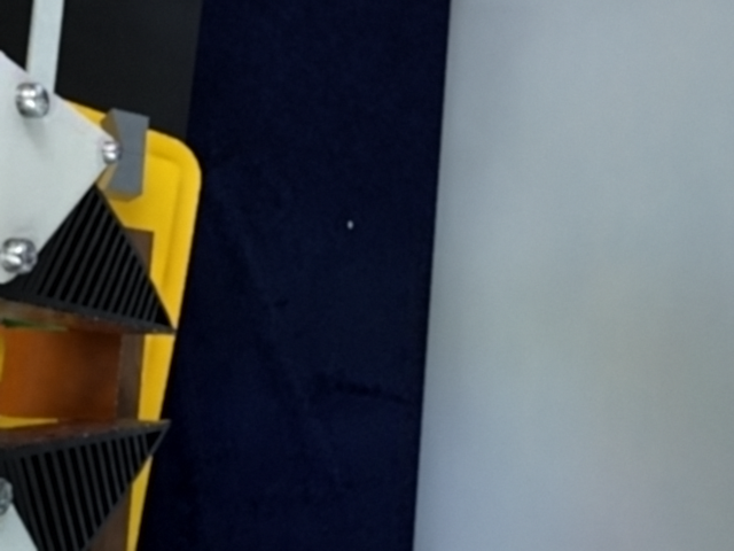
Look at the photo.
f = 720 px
How far away does the orange block @ (x=49, y=357) sit from the point where this was shot?
a. 780mm b. 227mm c. 1448mm d. 421mm
b.
How far away does the spot at pixel (x=335, y=488) sit from the point where this was shot?
a. 644mm b. 447mm
a.
How far away does the spot at pixel (x=466, y=413) sit from the point where this was shot?
a. 487mm b. 724mm
b.
